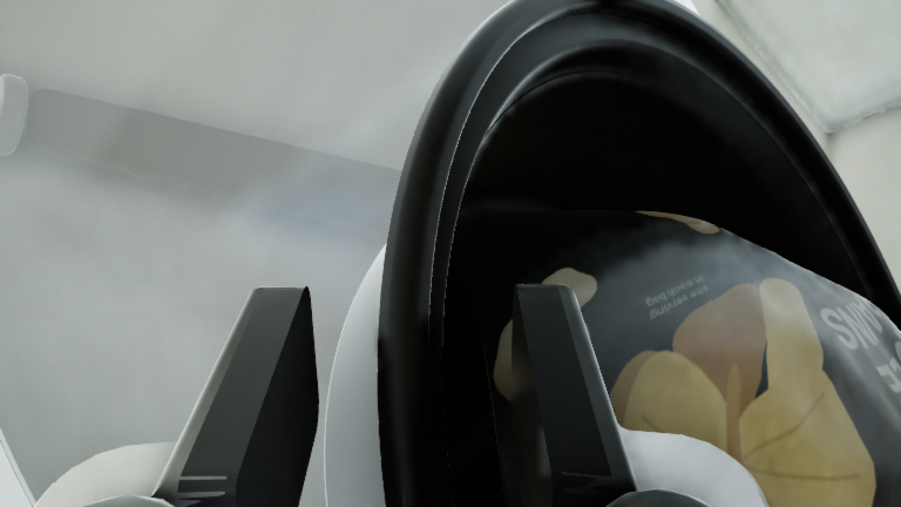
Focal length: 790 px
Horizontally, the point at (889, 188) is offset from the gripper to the right.
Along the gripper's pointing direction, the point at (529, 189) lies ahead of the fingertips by 10 centimeters.
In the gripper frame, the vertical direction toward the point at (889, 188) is down.
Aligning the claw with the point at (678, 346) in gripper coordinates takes 4 centimeters to the right and 1 centimeter down.
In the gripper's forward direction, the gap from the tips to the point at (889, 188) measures 22 centimeters.
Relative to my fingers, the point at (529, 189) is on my right.
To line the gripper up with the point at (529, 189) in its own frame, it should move 2 centimeters to the right and 2 centimeters down.
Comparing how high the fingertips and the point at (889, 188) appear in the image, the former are lower.
